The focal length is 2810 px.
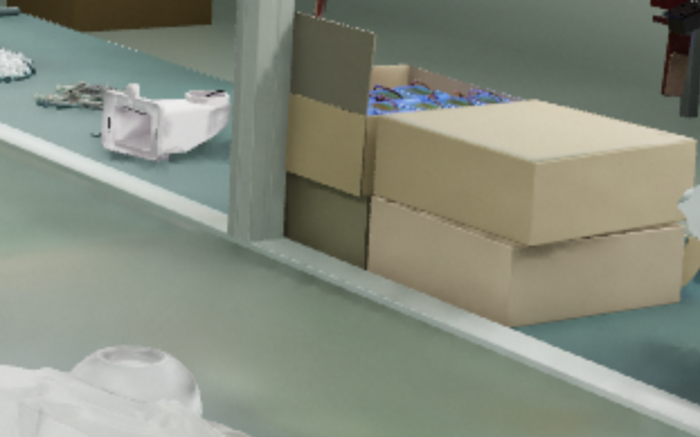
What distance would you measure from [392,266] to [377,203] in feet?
0.199

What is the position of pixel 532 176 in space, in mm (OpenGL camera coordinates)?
(156, 36, -2406)

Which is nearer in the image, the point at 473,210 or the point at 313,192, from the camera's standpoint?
the point at 473,210

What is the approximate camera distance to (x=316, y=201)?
266.5cm

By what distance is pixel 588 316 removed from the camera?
8.189 feet

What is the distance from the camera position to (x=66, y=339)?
2.347 meters

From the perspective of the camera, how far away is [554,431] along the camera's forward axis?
2.166 m

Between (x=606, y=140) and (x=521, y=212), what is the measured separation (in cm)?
13.3

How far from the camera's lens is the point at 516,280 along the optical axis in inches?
95.83

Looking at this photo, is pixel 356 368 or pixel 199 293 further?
pixel 199 293

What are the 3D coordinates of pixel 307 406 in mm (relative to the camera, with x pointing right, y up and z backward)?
(-33, -147, -2196)

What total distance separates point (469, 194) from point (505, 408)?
0.310 metres

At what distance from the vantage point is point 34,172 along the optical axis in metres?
2.961

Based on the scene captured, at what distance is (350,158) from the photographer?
8.517 feet

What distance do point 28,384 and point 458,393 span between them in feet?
1.696

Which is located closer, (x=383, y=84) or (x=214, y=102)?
(x=383, y=84)

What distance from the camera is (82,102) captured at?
3285 mm
